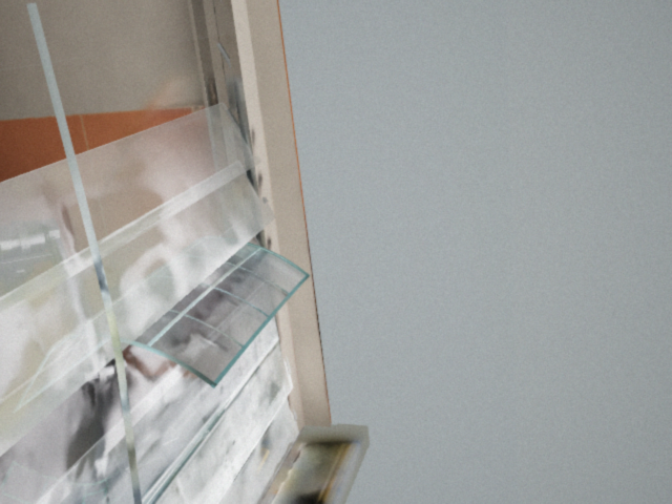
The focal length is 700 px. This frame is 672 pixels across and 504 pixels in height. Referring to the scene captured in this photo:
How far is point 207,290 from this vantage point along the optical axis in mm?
894

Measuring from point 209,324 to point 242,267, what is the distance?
16.3 centimetres

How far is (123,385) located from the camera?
657mm

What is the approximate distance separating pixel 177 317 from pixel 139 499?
21.1 cm

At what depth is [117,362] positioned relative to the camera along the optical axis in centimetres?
65.4

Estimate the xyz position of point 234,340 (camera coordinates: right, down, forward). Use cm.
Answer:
(-11.9, 10.4, 82.4)

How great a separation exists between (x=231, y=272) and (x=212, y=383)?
23.2cm

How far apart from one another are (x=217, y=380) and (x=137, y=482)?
13.1 cm

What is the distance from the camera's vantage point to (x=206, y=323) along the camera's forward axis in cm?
82.8

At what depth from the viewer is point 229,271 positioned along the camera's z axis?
0.955 m

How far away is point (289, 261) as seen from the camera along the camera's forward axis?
1048 millimetres

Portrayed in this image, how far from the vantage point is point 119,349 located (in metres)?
0.653

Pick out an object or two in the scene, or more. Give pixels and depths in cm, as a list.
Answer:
- translucent gridded panel (195, 322): 82.5 cm

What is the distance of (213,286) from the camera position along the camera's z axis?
0.908 m

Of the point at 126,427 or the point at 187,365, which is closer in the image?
the point at 126,427

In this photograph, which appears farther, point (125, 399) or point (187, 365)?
point (187, 365)

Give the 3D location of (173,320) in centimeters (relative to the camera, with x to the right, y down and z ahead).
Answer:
(-18.8, 8.0, 81.6)
